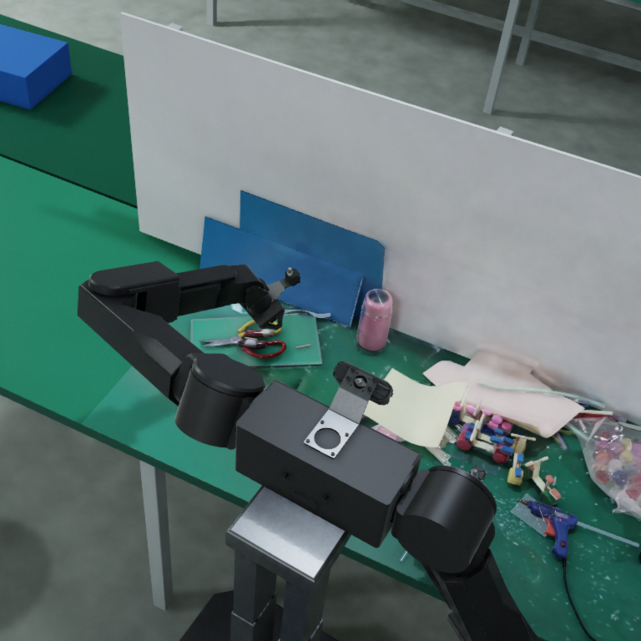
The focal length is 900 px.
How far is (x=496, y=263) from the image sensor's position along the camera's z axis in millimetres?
1935

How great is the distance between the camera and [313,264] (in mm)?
2162

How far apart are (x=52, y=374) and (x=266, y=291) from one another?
536mm

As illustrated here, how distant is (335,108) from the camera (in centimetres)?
185.2

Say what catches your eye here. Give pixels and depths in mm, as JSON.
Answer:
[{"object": "pink thermos bottle", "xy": [368, 336], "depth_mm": 2115}, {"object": "blue hot glue gun", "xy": [561, 524], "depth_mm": 1826}, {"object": "toy scooter", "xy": [503, 456], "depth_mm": 1928}, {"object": "large yellow sheet", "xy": [430, 416], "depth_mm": 1992}, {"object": "pale pink sheet", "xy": [496, 371], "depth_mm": 2095}]

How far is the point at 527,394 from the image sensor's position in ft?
6.739

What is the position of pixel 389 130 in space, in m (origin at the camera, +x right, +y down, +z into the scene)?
(0.140, -0.385, 1.830)

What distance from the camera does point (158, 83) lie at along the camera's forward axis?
2.020 meters

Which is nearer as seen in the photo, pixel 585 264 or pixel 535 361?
pixel 585 264

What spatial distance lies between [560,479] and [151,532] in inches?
38.11

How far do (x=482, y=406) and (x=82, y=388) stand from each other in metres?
0.893

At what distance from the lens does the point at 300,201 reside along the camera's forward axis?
2060 millimetres

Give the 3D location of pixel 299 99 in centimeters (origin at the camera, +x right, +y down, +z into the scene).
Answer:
(-4.4, -45.9, 187.8)

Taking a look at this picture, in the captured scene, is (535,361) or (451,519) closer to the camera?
(451,519)

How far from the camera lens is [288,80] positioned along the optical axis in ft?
6.096

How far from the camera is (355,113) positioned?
1.839m

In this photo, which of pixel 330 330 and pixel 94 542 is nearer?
pixel 330 330

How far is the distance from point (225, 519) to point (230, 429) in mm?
1327
